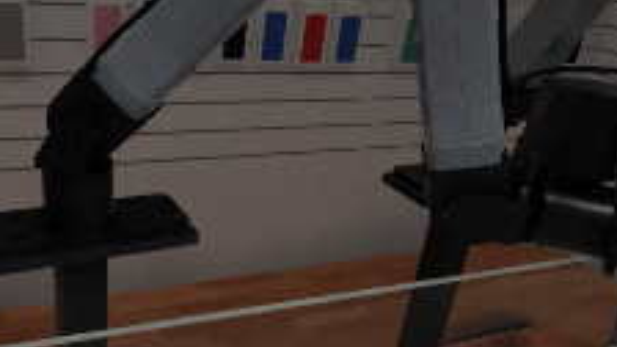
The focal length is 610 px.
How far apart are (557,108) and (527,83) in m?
0.281

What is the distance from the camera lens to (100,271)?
55.4cm

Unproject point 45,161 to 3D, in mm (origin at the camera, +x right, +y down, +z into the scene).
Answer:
(-216, -10, 481)

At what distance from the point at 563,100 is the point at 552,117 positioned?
1.3cm

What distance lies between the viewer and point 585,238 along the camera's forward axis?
1.551 ft

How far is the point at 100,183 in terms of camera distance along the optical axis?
20.19 inches

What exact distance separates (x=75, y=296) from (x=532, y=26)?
54.9cm

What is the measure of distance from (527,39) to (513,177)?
26.8 cm

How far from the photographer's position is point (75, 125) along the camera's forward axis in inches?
18.39

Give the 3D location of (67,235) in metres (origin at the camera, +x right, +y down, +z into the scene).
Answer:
(-0.212, 0.054, 0.512)

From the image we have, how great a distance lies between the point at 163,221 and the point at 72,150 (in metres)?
0.123

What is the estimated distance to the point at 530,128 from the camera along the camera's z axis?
0.479 meters

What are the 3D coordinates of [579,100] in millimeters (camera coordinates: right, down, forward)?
(182, -48, 448)

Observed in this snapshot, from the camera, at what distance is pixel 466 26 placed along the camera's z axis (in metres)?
0.431

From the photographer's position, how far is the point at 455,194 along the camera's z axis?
465 millimetres

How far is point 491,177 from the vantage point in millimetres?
458

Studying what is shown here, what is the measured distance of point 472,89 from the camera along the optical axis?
44.5 centimetres
